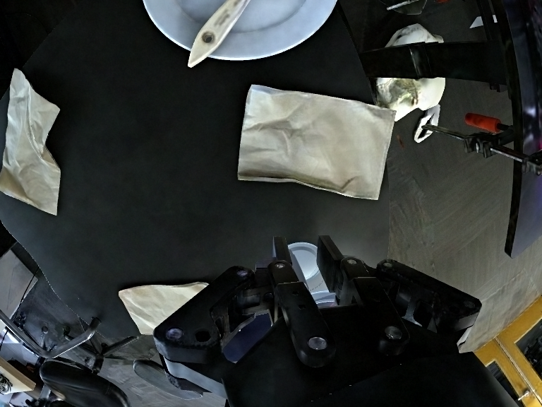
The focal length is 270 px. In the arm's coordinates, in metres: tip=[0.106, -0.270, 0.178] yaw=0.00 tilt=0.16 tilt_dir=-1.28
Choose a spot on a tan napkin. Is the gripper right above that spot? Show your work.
Tan napkin: at (327, 129)
Where the gripper would land: (276, 183)
Error right in the image ≈ 0.051 m
Error up in the image ≈ 0.059 m
Image right, in the arm's axes = (cos(yaw), sin(yaw)) = (cos(0.00), sin(0.00)) = (1.000, 0.000)
Image up, in the arm's axes = (-sin(yaw), cos(yaw)) = (0.000, 1.000)
Move = error right × image right + error up × image up = 0.051 × (1.000, 0.000) + 0.059 × (0.000, 1.000) = (0.051, 0.059) m
Goal = tip + move = (0.106, -0.270) + (0.051, 0.059) = (0.157, -0.211) m
Length of the move = √(0.051² + 0.059²) = 0.078 m
Lined up (within 0.02 m)? 0.078 ≥ 0.02, so no
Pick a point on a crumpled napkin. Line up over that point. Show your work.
Crumpled napkin: at (40, 183)
Where the gripper would land: (276, 183)
Error right in the image ≈ -0.292 m
Error up in the image ≈ 0.012 m
Image right, in the arm's axes = (cos(yaw), sin(yaw)) = (cos(0.00), sin(0.00)) = (1.000, 0.000)
Image up, in the arm's axes = (-sin(yaw), cos(yaw)) = (0.000, 1.000)
Move = error right × image right + error up × image up = -0.292 × (1.000, 0.000) + 0.012 × (0.000, 1.000) = (-0.292, 0.012) m
Goal = tip + move = (0.106, -0.270) + (-0.292, 0.012) = (-0.186, -0.258) m
Length of the move = √((-0.292)² + 0.012²) = 0.292 m
Already lined up (within 0.02 m)? 0.292 ≥ 0.02, so no
